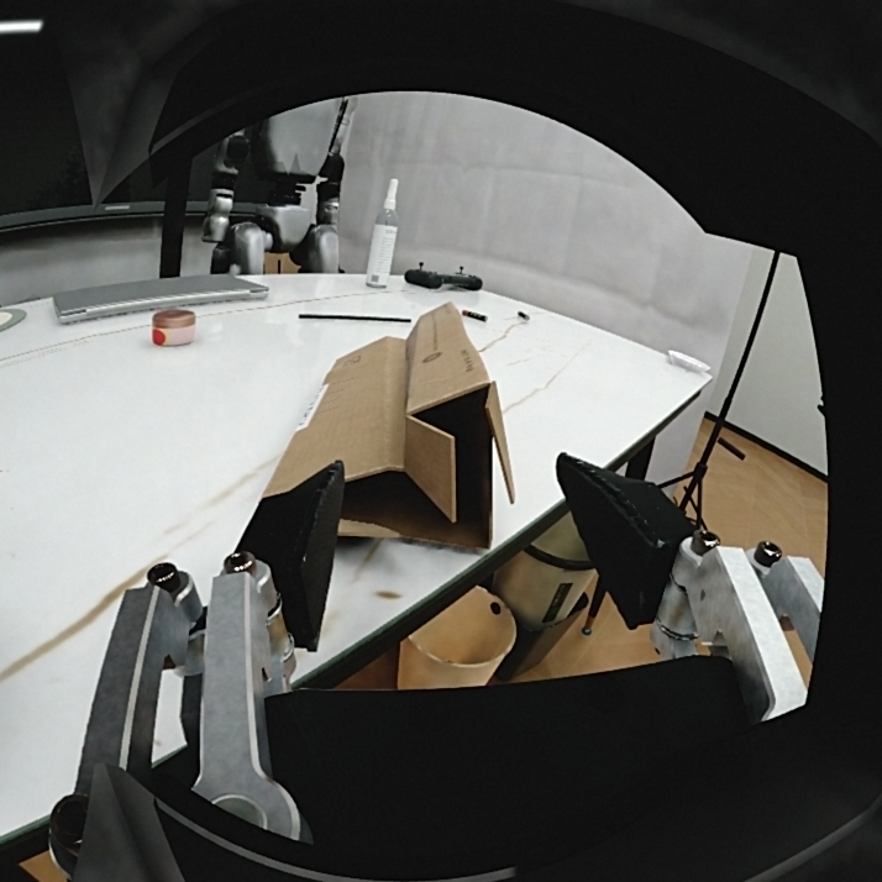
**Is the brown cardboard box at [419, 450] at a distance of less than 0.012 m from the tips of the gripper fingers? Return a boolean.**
false

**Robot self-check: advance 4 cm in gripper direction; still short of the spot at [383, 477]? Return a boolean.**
true

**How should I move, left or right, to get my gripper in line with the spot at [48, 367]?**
The answer is left.

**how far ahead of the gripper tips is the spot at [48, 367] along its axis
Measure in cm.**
Around 19.9 cm to go.

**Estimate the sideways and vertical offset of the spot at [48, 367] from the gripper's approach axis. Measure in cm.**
It's 32.9 cm left and 1.6 cm up.

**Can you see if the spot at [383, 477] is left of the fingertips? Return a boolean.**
true

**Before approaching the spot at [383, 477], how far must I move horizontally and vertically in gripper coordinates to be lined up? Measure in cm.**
Move the gripper 2.6 cm left and 4.5 cm down.

